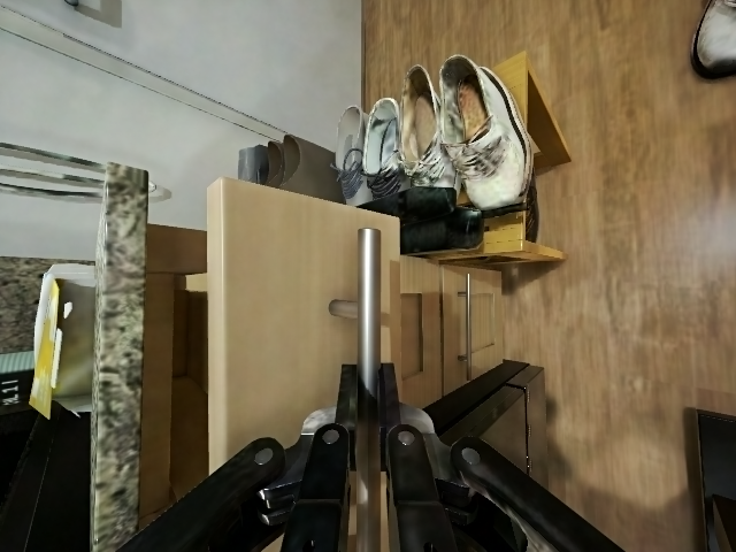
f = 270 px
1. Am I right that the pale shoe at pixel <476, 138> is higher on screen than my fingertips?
Yes.
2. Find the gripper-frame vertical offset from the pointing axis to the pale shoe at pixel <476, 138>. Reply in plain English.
In the gripper's own frame, the vertical correction needed to align with the pale shoe at pixel <476, 138> is 6.2 inches up.
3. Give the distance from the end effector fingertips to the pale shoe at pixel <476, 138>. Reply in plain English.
The pale shoe at pixel <476, 138> is 13.9 inches away.
